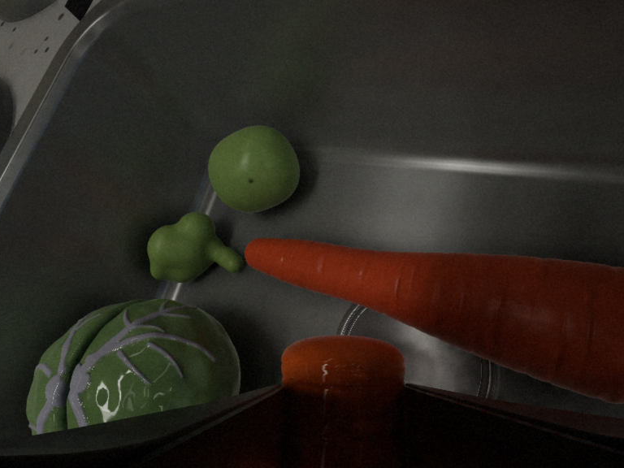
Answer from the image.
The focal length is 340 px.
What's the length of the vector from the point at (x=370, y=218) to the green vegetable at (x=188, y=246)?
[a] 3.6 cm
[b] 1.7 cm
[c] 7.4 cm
[c]
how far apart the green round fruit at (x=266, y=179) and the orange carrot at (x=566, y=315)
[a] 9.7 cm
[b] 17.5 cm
[a]
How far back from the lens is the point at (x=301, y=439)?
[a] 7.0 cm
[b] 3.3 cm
[a]
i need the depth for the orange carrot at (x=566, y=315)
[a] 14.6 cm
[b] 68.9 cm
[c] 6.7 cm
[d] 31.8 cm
[c]
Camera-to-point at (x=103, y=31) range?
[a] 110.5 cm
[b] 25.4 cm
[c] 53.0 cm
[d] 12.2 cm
[d]
